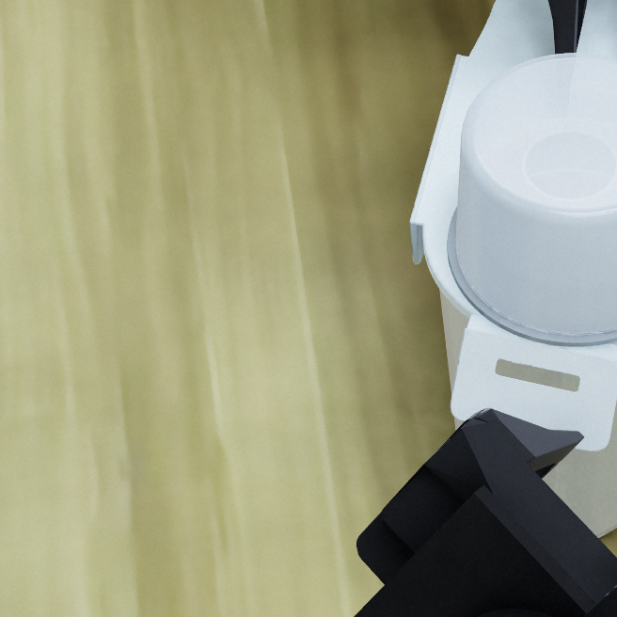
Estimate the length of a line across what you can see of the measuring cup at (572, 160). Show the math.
Actual span ≈ 9.6 cm
Edge pixels: (572, 52), (572, 347)
Span in pixels = 347 - 52 = 295 px
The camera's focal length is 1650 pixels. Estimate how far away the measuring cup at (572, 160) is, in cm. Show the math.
Distance = focal length × actual span / span in pixels = 1650 × 9.6 / 295 = 53.7 cm
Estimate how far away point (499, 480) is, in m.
0.442
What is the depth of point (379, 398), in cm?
72.1
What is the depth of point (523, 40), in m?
0.631
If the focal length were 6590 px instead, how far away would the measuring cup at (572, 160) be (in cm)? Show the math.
Distance = focal length × actual span / span in pixels = 6590 × 9.6 / 295 = 214.5 cm
